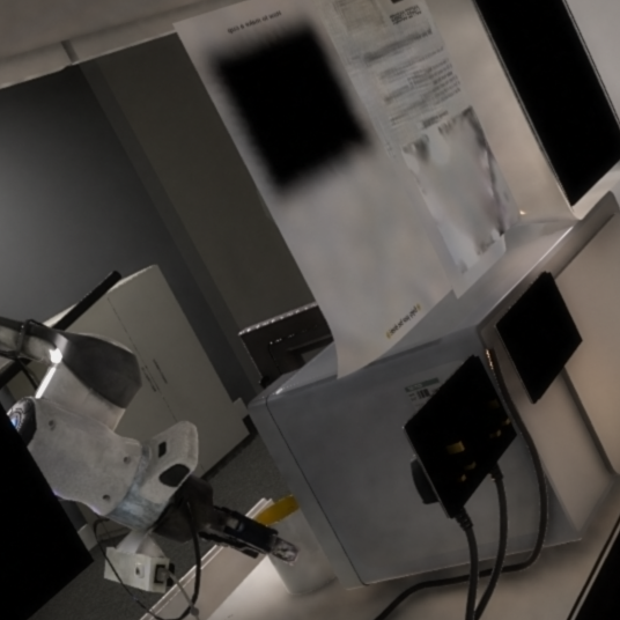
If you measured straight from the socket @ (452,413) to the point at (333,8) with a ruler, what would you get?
14.3 inches
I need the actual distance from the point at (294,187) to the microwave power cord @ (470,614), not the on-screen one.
14.9 inches
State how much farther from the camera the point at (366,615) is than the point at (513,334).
6.5 inches
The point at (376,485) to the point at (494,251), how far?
10.8 inches
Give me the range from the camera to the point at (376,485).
47.9 inches
